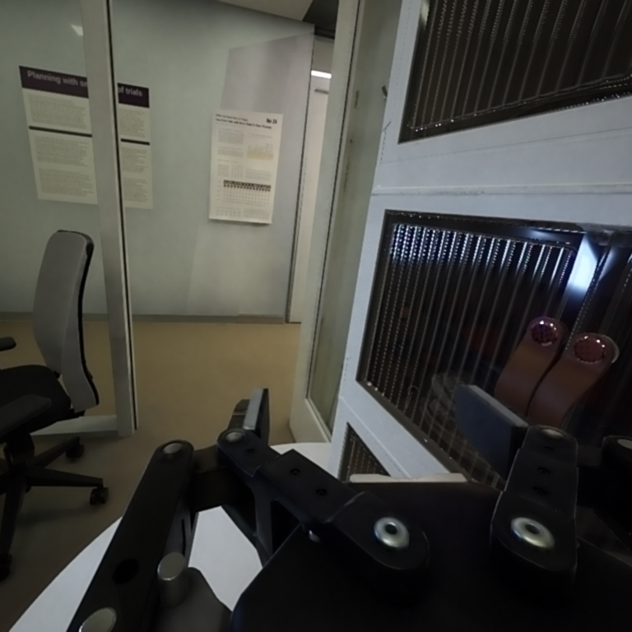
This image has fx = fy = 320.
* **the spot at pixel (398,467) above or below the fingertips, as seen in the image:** Below.
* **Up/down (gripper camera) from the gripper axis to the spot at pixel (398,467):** Down.
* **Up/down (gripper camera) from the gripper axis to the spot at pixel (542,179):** Up.
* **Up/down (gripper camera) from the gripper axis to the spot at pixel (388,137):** Up.
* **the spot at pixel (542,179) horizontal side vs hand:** Right.
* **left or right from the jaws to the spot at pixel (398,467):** Right.
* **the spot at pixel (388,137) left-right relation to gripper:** Right.
